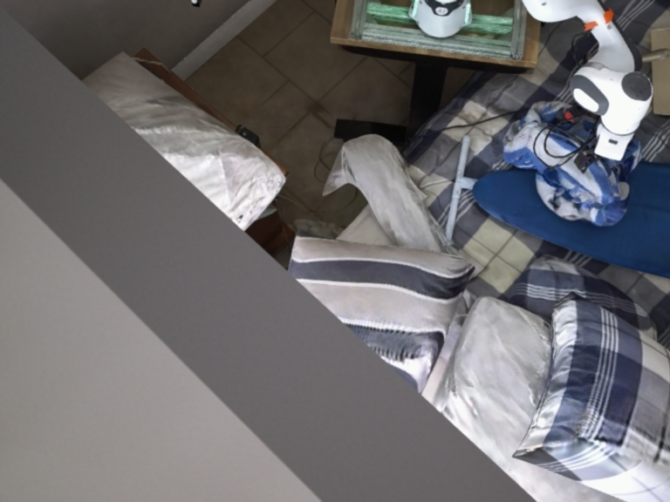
Estimate how far from the lens the light grey sheet @ (399, 207) is. (in meters)
=> 2.30 meters
Does the camera see pixel (270, 444) from a shorter distance than pixel (456, 313)?
=> yes
How much distance separates the camera from pixel (515, 105) (meters)?
=> 2.45 meters
What's the camera depth reading for pixel (619, 203) (meters)?
=> 2.18 meters
camera to pixel (171, 124) distance pls
(in meters)
=> 2.21 meters
Depth reading at pixel (439, 27) (meters)?
=> 2.35 meters
How far from the camera would you say pixel (434, 0) is (meters)?
=> 2.26 meters
